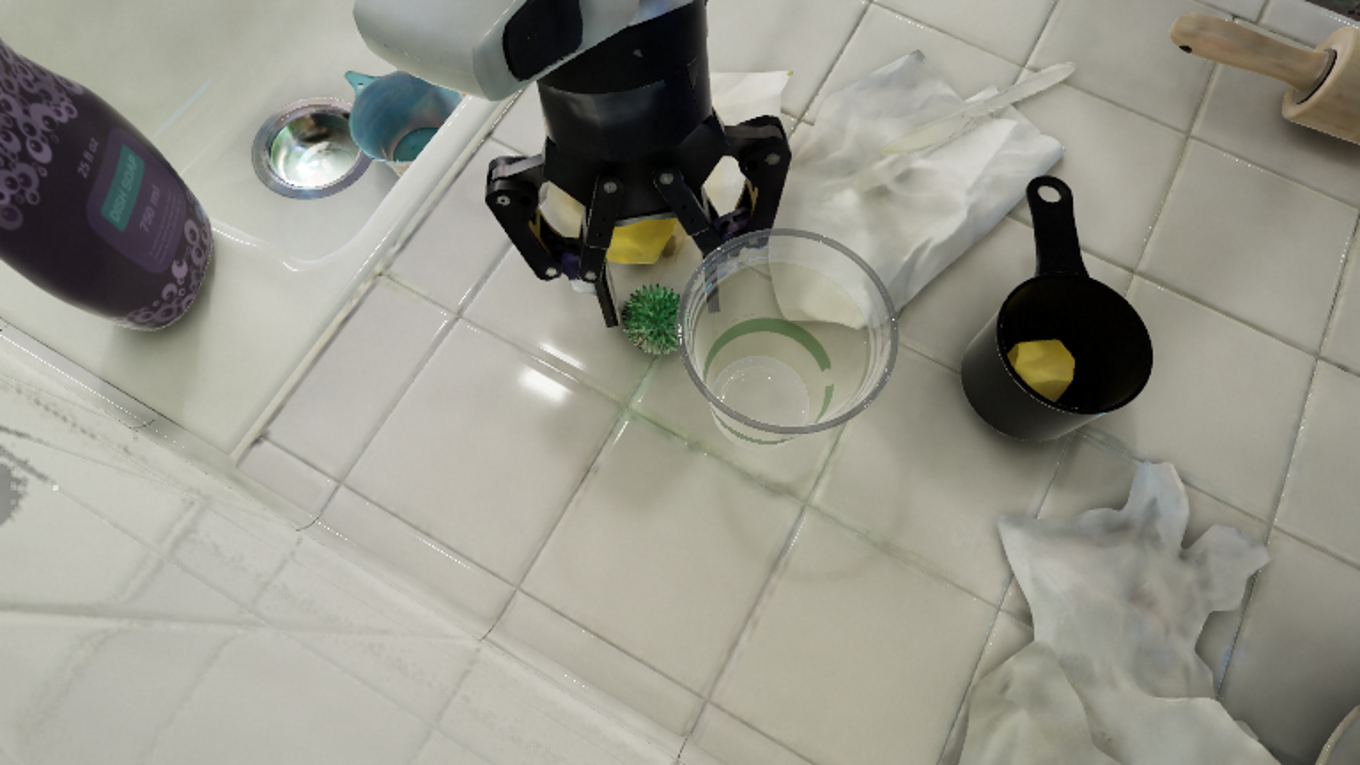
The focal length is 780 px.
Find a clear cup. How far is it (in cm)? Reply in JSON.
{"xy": [808, 332], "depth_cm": 40.1}
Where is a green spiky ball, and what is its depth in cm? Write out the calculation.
Pixel: (656, 332)
Endpoints: (649, 352), (651, 283)
Size in the image = √((651 - 649)² + (352 - 283)²) = 69 px
Actual size ≈ 3.8 cm
Depth = focal length × actual size / size in the image = 780 × 3.8 / 69 = 43.0 cm
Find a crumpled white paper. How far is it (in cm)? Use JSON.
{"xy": [1093, 641], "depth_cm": 37.8}
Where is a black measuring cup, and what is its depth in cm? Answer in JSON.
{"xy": [1102, 324], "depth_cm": 41.1}
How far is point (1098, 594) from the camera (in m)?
0.383
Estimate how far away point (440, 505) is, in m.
0.414
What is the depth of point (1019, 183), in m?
0.472
